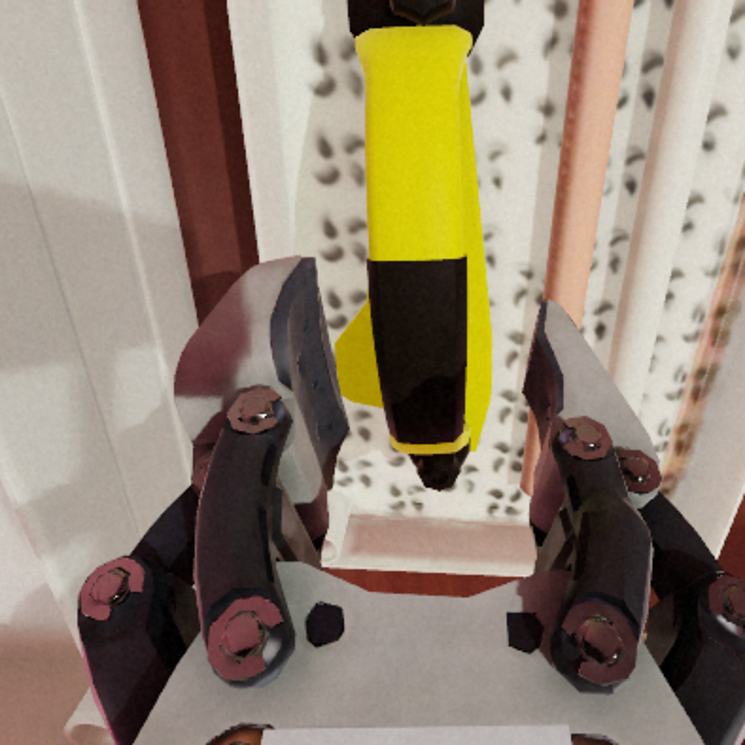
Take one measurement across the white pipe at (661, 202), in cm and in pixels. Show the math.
Actual size ≈ 1.5 cm
Endpoints: (639, 197), (686, 208)
Size in pixels = √((686 − 639)² + (208 − 197)²) = 48 px
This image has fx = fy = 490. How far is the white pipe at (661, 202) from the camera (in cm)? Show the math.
Depth = focal length × actual size ÷ size in pixels = 490 × 1.5 ÷ 48 = 15.3 cm
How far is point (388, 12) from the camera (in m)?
0.123
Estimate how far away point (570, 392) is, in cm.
9.8
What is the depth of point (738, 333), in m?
0.193
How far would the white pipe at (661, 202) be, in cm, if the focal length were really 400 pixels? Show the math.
Depth = focal length × actual size ÷ size in pixels = 400 × 1.5 ÷ 48 = 12.5 cm
